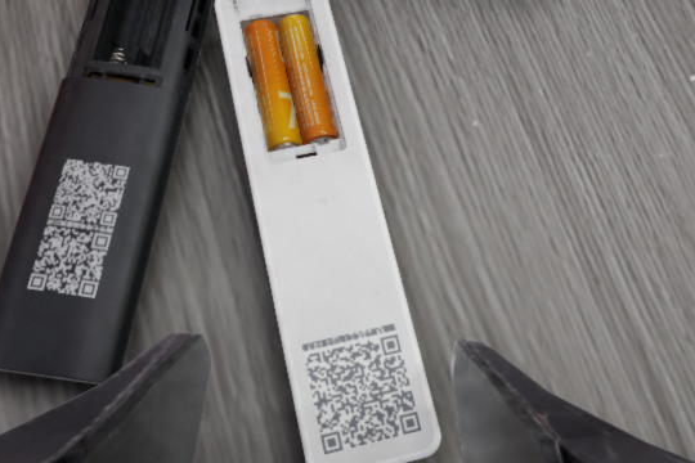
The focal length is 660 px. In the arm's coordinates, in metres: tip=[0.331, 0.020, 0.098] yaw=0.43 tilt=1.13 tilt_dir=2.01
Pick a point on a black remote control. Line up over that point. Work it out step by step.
Black remote control: pixel (40, 326)
Going straight down, the gripper lands at: (332, 346)
Offset right in the image ≈ -0.079 m
Offset up in the image ≈ 0.005 m
Image right, in the arm's axes = (cos(yaw), sin(yaw)) = (cos(0.43), sin(0.43)) = (0.909, 0.417)
Image up, in the arm's axes = (-sin(yaw), cos(yaw)) = (-0.417, 0.909)
Move = offset right × image right + offset up × image up = -0.079 × (0.909, 0.417) + 0.005 × (-0.417, 0.909) = (-0.074, -0.028) m
New position = tip + move = (0.331, 0.020) + (-0.074, -0.028) = (0.257, -0.008) m
Length of the move = √((-0.074)² + (-0.028)²) = 0.079 m
Lined up to begin with (within 0.02 m)? 0.079 ≥ 0.02, so no
